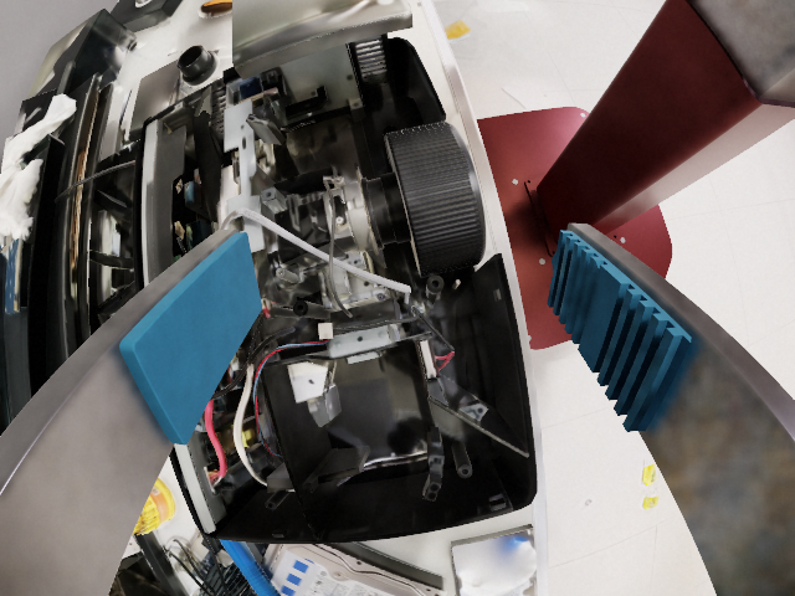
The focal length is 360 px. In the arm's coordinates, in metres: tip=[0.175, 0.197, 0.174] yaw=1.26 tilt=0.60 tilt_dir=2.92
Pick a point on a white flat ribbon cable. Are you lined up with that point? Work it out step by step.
White flat ribbon cable: at (322, 255)
Where the gripper would land, going straight down: (416, 306)
Gap right in the image ≈ -0.051 m
Gap up in the image ≈ 0.027 m
Image right, in the arm's axes = (cos(yaw), sin(yaw)) = (cos(1.26), sin(1.26)) = (0.306, 0.952)
Image up, in the arm's axes = (-sin(yaw), cos(yaw)) = (-0.952, 0.306)
Move = gap right × image right + gap up × image up = -0.051 × (0.306, 0.952) + 0.027 × (-0.952, 0.306) = (-0.041, -0.040) m
Goal = tip + move = (0.175, 0.197) + (-0.041, -0.040) = (0.134, 0.157) m
Distance to move = √((-0.041)² + (-0.040)²) = 0.057 m
Lined up (within 0.02 m)? 0.057 ≥ 0.02, so no
